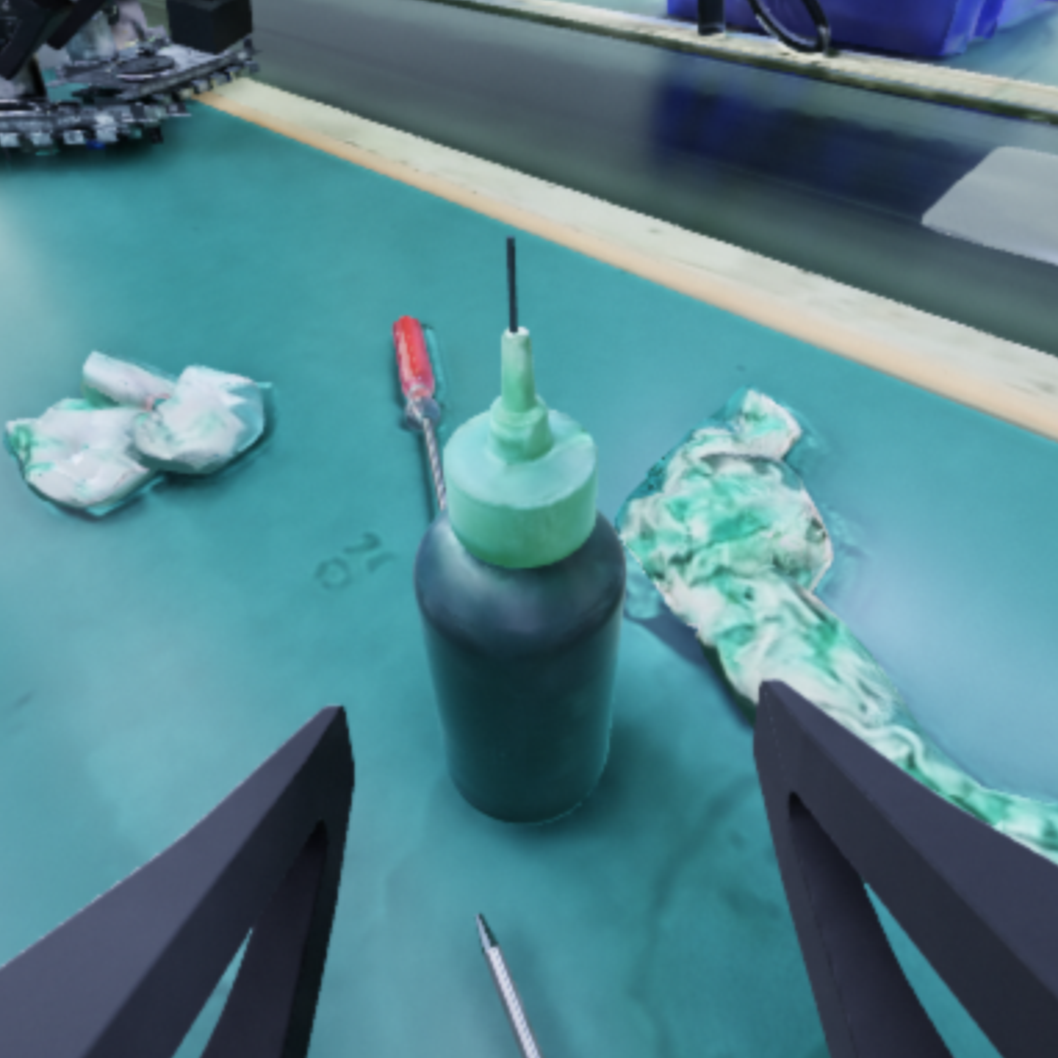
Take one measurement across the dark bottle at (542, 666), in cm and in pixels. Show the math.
Physical span ≈ 3.2 cm
Edge pixels: (426, 666), (617, 666)
Span in the image = 617 − 426 = 191 px
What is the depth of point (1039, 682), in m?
0.17
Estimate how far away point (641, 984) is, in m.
0.13
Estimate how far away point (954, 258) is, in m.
0.35
